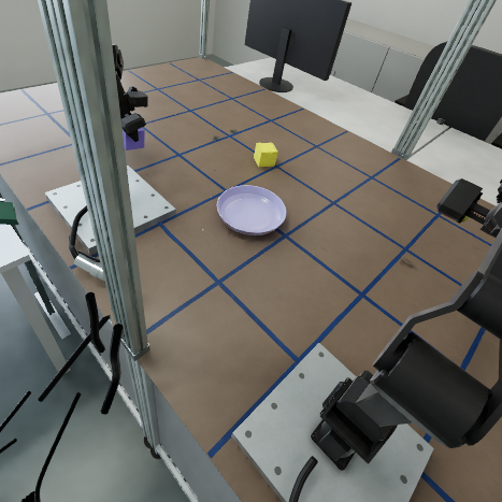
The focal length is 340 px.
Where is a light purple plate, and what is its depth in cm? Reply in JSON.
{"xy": [261, 205], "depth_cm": 99.7}
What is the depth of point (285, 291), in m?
0.79
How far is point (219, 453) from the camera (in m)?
0.54
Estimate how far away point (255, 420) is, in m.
0.56
